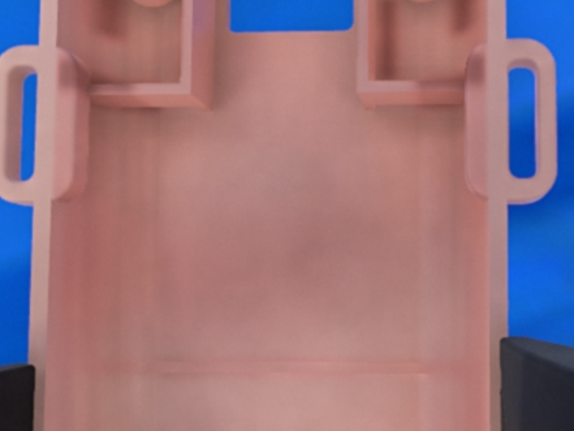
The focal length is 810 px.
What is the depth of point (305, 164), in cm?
8.1
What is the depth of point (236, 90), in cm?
8.2
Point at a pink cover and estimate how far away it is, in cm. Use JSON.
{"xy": [175, 199], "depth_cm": 8.2}
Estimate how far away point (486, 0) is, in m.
0.07
